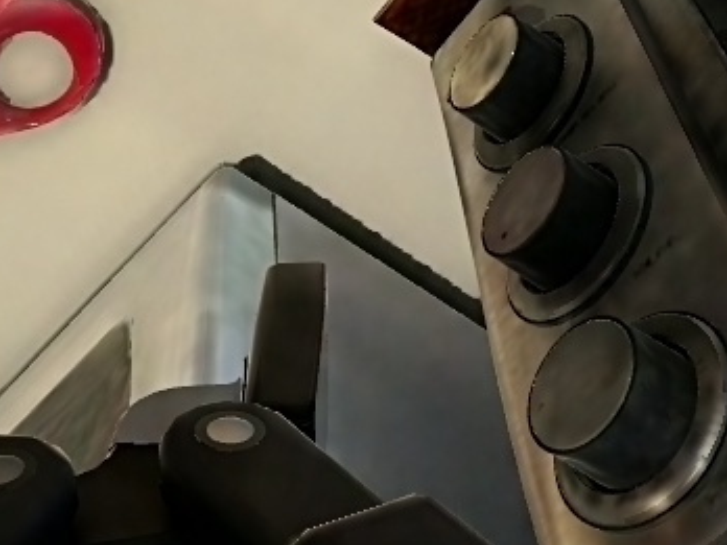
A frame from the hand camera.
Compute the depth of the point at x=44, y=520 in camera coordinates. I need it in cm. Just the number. 10.8
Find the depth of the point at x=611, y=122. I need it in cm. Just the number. 32.8
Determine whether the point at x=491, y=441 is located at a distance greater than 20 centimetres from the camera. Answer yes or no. Yes
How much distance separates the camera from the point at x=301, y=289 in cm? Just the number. 14.9
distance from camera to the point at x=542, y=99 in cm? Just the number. 34.9
